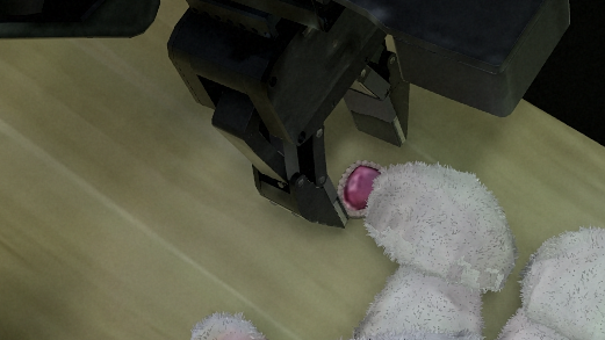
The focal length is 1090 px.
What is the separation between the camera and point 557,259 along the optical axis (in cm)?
48.1

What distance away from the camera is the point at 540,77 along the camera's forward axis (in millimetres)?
804

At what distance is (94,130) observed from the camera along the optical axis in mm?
579

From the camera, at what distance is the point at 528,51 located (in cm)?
34.8

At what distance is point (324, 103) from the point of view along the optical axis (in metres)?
0.45

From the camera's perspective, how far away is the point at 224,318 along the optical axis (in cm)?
42.8

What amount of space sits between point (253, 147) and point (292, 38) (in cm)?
5.6

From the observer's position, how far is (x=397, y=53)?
360mm

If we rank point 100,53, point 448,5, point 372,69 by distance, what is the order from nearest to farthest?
point 448,5 < point 372,69 < point 100,53

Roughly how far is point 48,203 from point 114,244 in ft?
0.14

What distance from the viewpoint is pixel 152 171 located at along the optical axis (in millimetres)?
567

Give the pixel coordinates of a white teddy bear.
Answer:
(398, 339)

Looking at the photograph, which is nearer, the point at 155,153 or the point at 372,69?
the point at 372,69

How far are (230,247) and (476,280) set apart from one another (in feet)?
0.42

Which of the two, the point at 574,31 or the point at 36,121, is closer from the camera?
the point at 36,121

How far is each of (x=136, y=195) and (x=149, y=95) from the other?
58 mm

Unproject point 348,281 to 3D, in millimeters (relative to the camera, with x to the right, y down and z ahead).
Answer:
(23, 55, 535)

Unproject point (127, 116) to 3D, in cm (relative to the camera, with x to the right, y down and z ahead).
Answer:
(-9.3, -2.8, 58.1)
